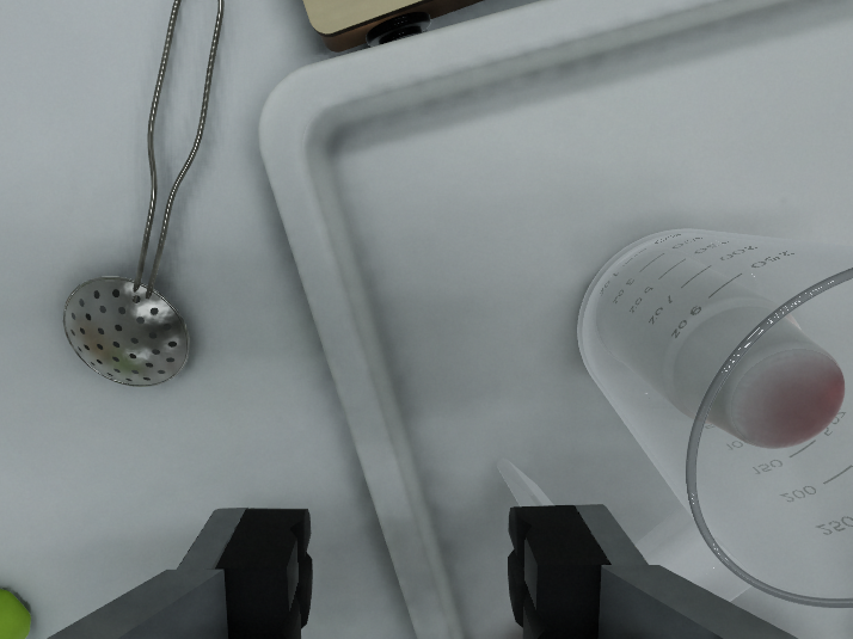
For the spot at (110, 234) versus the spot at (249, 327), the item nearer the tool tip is the spot at (249, 327).
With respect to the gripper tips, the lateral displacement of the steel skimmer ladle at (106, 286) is 10 cm left.
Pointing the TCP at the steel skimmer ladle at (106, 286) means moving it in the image up.
